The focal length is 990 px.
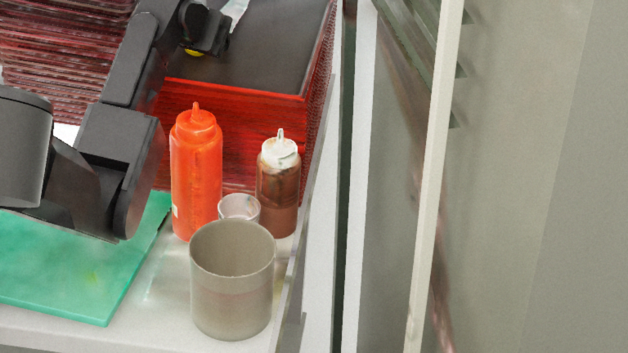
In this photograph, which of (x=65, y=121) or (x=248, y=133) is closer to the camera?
(x=248, y=133)

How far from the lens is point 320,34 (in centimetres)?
163.7

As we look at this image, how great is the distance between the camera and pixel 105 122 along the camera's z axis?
4.332ft

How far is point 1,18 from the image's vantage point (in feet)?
5.23

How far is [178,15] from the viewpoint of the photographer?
1.42m

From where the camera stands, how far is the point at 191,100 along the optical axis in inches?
59.71

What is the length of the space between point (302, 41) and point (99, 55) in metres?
0.34

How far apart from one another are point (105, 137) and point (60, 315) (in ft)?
0.92

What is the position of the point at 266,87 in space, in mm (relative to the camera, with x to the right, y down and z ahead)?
(-73, -139, 1530)

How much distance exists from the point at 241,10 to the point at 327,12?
0.15 meters

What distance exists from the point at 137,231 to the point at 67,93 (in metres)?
0.30

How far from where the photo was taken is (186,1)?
4.663 feet

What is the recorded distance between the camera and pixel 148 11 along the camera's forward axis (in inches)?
55.38

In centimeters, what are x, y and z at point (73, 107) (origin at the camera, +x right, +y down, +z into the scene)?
(-41.8, -12.0, 171.0)

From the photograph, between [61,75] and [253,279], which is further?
[61,75]

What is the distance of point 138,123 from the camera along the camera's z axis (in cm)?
131.9

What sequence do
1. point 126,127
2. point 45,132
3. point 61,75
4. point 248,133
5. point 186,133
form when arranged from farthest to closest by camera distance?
point 61,75 → point 248,133 → point 186,133 → point 126,127 → point 45,132
